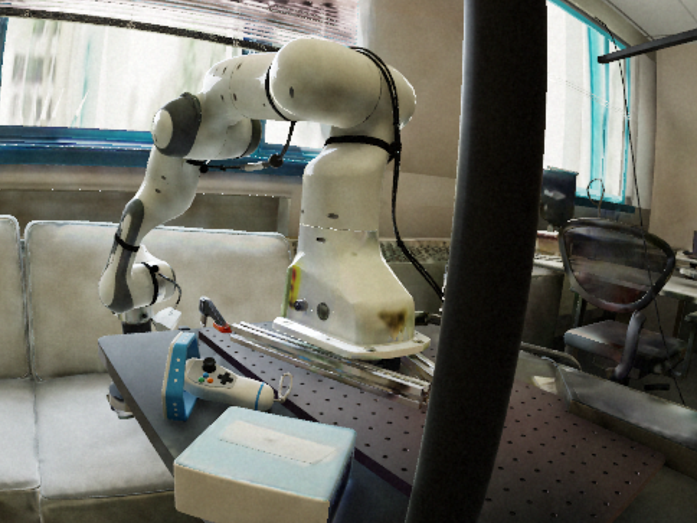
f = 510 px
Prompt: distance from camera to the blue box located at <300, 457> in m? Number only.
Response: 0.356

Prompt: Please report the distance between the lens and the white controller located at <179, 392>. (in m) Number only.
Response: 0.462

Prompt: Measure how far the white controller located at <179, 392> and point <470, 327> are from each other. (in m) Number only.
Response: 0.365

